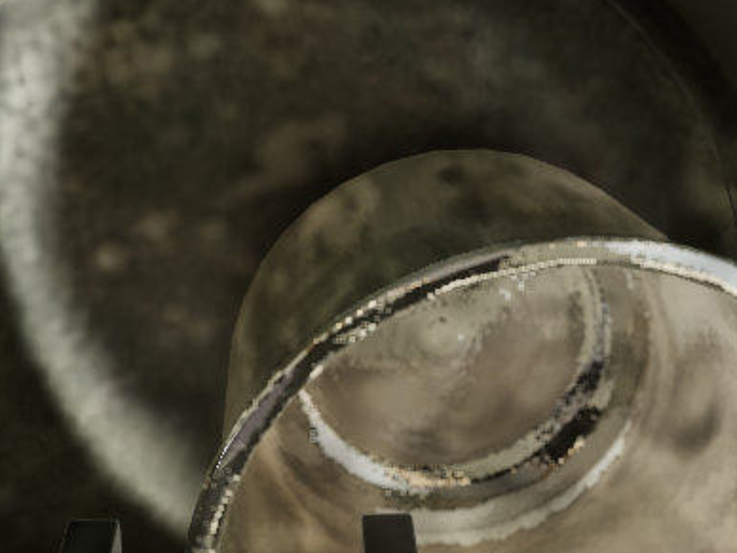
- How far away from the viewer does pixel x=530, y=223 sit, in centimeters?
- The camera is 17.6 centimetres from pixel x=530, y=223.
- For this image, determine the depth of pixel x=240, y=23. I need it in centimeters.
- It's roughly 21.8 centimetres from the lens.
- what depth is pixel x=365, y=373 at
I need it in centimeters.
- Estimated at 25.0 centimetres.
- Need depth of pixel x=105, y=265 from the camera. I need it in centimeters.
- 23.2 centimetres.
